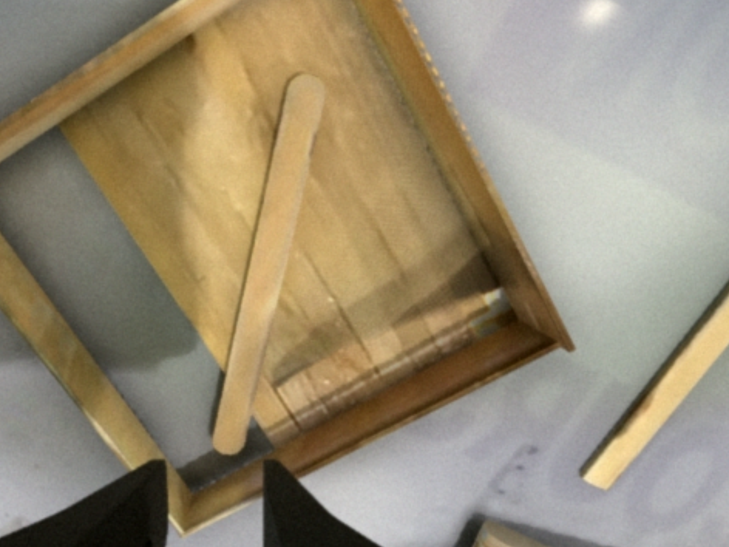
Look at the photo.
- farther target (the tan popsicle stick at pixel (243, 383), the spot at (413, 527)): spot at (413, 527)
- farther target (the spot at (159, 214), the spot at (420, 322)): spot at (420, 322)
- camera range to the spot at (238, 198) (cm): 12.6
